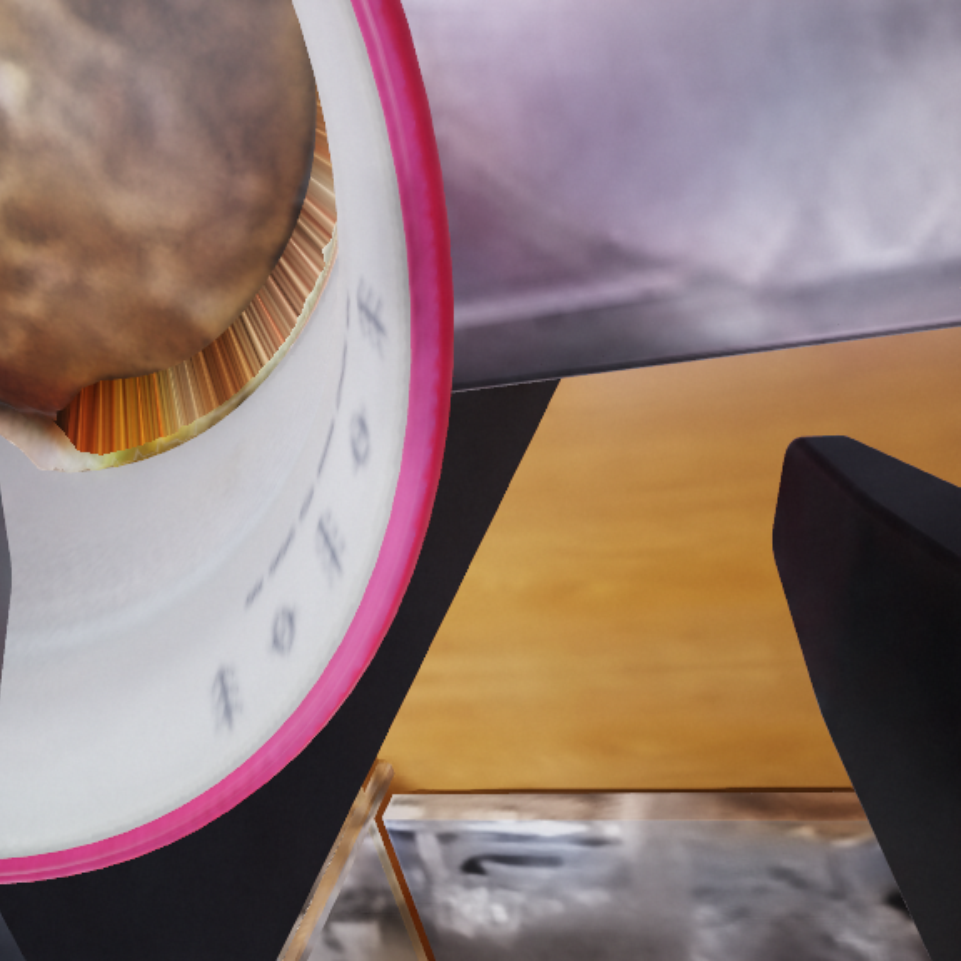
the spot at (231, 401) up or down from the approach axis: down
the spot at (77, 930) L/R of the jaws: left
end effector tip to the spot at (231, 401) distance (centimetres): 11.3
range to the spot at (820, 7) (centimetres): 19.8
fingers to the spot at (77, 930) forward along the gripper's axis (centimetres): 19.6
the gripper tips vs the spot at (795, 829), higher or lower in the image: higher
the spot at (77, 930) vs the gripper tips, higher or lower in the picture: lower
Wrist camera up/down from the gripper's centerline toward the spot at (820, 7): up
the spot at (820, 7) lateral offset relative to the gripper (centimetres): 6.6 to the right
